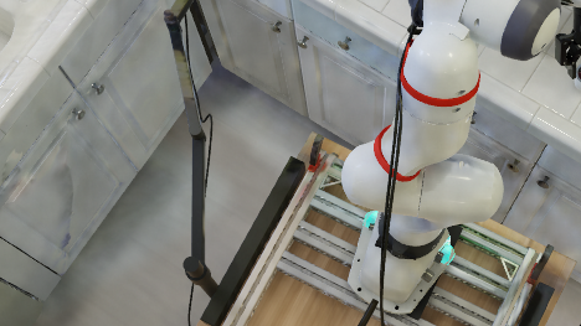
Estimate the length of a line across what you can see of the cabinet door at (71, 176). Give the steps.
True size: about 37.3 cm
Edges: (18, 247), (106, 130)
Size in the image = sqrt((106 - 18)^2 + (247 - 130)^2) = 146 px
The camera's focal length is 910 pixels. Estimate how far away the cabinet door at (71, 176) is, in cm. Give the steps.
Distance from the camera = focal length * true size / size in the image = 910 * 37.3 / 146 = 232.5 cm
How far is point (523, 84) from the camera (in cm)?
185.7
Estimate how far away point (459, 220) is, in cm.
143.7
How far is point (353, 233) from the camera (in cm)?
183.3
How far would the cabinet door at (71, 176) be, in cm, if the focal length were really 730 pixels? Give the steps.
Distance from the camera = focal length * true size / size in the image = 730 * 37.3 / 146 = 186.5 cm
